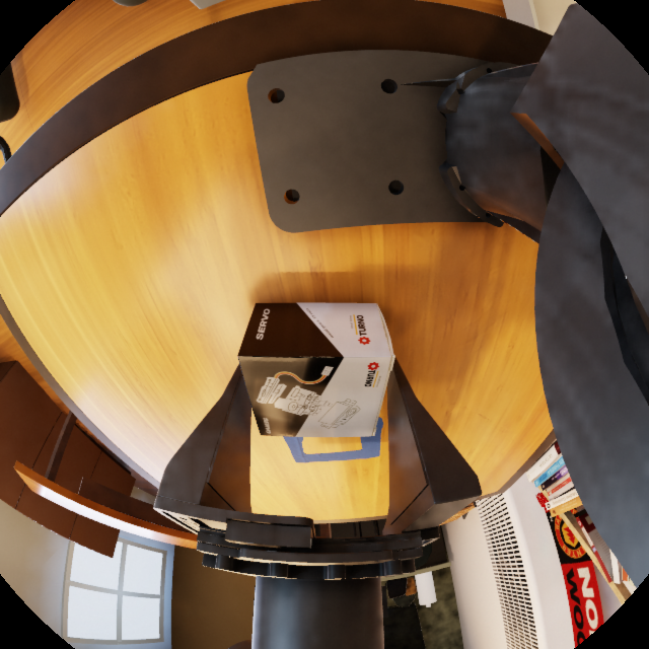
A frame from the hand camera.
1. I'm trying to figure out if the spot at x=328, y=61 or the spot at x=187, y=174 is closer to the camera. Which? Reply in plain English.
Comparing how far the spot at x=328, y=61 and the spot at x=187, y=174 are from the camera, the nearer is the spot at x=328, y=61.
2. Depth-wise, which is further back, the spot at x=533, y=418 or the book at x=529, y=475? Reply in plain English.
Of the spot at x=533, y=418 and the book at x=529, y=475, the one farther from the camera is the book at x=529, y=475.
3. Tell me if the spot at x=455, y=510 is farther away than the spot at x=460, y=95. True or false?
True
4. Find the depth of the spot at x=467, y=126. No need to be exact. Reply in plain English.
The camera depth at the spot at x=467, y=126 is 7 cm.
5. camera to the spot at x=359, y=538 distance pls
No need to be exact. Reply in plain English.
Looking through the camera, the spot at x=359, y=538 is about 8 cm away.
